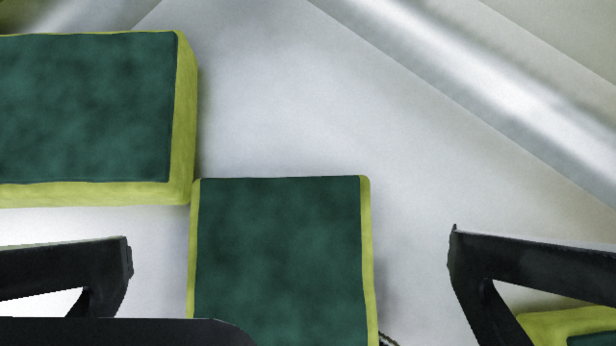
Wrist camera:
Quick one: fingertip distance to the spot at 370,166? Report lengths in cm.

~6.9cm

How far away is the spot at 183,176 from the hand's fingertips? Report lengths in cm.

~6.3cm

In the gripper's own frame, where vertically is the spot at 106,80 compared with the gripper's line of pointing? Report lengths in cm.

4.9cm up

Operator check: the spot at 106,80 left or right of TCP?

left

